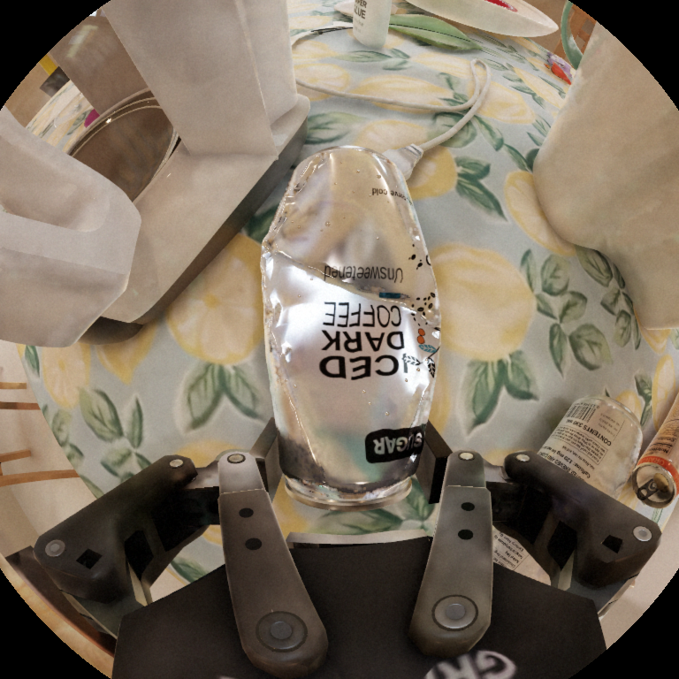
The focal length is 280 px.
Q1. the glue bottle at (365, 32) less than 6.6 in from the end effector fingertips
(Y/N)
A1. N

